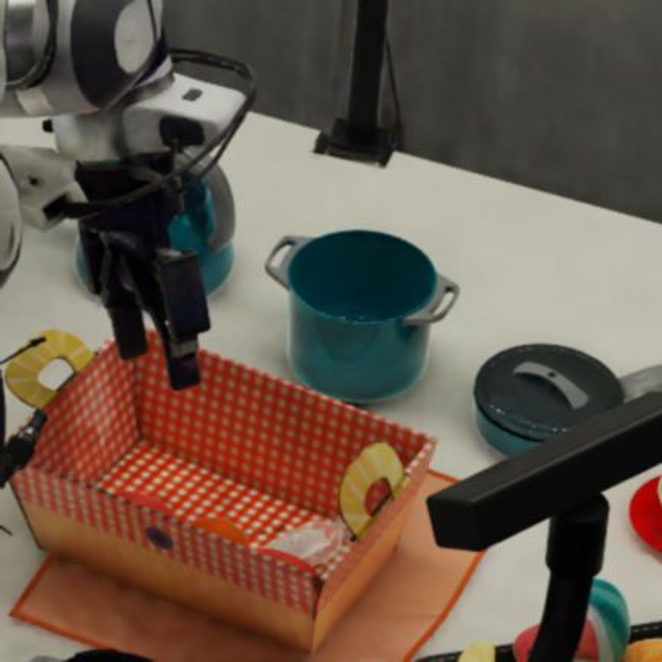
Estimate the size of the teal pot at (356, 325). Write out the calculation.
Actual size ≈ 13.7 cm
Opposite edges: (362, 229), (362, 401)
Size in pixels = 401 - 229 = 172 px
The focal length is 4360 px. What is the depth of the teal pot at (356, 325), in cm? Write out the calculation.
Distance = focal length × actual size / size in pixels = 4360 × 13.7 / 172 = 347.3 cm
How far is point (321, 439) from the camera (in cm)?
315.5
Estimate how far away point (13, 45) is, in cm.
283.0
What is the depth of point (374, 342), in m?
3.255
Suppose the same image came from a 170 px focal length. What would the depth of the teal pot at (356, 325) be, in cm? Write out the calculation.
Distance = focal length × actual size / size in pixels = 170 × 13.7 / 172 = 13.5 cm
